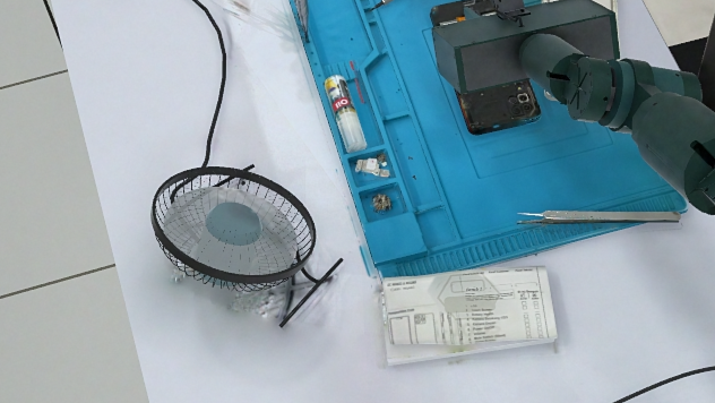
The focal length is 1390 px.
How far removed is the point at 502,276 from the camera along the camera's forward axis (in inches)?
50.47

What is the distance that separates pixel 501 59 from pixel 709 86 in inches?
18.70

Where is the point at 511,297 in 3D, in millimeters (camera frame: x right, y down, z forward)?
(141, 88, 1269)

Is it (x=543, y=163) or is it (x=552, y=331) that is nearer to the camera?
(x=552, y=331)

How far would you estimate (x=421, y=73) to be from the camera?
1419 mm

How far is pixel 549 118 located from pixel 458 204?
13.5 cm

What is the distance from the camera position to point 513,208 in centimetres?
133.0

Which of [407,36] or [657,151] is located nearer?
[657,151]

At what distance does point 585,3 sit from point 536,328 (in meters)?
0.302

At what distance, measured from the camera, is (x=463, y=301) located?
4.157 ft

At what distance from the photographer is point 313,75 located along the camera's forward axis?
1413 millimetres

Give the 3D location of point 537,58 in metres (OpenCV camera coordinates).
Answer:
(0.152, -0.121, 1.168)

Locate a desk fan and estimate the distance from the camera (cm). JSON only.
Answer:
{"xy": [259, 250], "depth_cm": 125.0}

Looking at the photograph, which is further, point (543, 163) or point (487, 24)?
point (543, 163)

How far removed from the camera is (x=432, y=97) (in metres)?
1.402

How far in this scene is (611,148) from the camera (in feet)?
4.463

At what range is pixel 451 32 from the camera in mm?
1263

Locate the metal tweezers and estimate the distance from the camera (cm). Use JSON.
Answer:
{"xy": [561, 216], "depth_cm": 130.6}

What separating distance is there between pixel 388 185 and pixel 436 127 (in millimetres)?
86

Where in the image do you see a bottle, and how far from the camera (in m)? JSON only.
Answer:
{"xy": [349, 127], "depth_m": 1.363}
